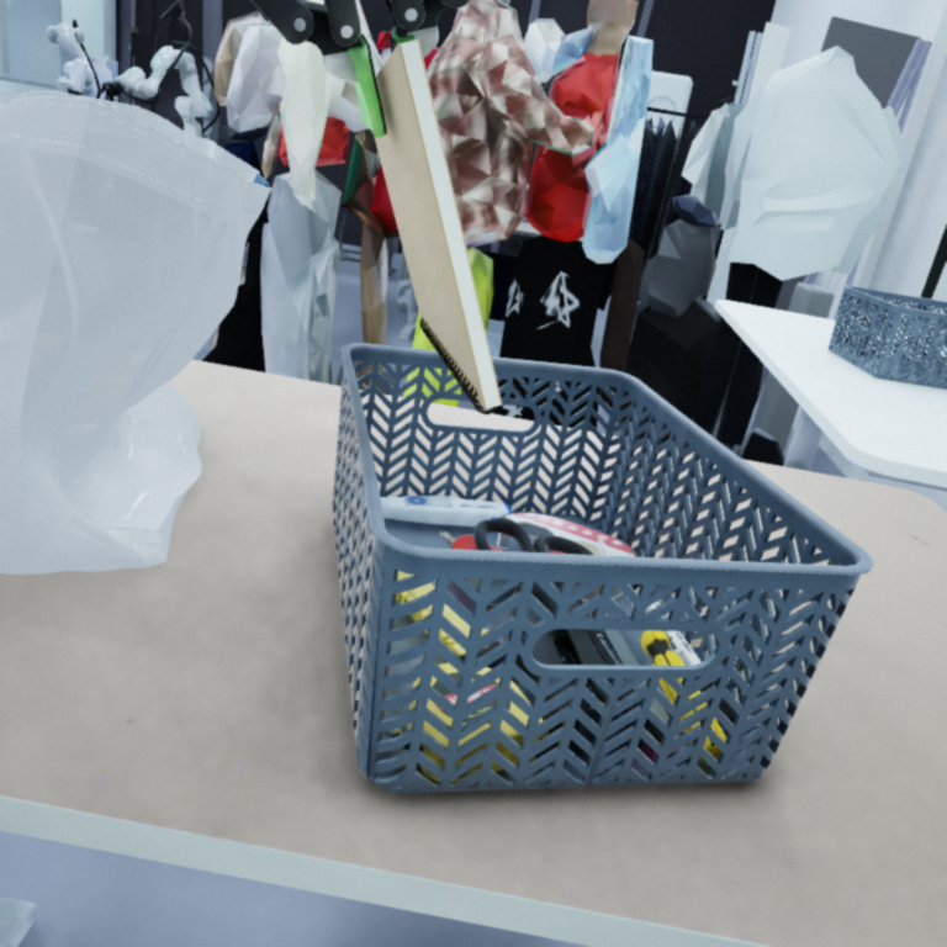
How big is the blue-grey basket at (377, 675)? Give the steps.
Physical size ~ 24.6 cm
Opposite edges: (339, 569), (866, 552)
Apparent size = sqrt((866 - 339)**2 + (569 - 552)**2) = 527 px
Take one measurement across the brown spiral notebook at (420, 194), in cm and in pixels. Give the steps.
Physical size ~ 13.9 cm
Opposite edges: (389, 56), (466, 394)
Apparent size = sqrt((466 - 389)**2 + (394 - 56)**2) = 347 px
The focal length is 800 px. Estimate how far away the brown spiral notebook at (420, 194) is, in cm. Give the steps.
Depth = focal length * physical size / apparent size = 800 * 13.9 / 347 = 32.0 cm
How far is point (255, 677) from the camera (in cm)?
40.8
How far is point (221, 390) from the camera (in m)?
0.80
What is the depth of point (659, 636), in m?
0.45
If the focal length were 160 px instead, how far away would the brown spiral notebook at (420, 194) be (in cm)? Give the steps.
Depth = focal length * physical size / apparent size = 160 * 13.9 / 347 = 6.4 cm
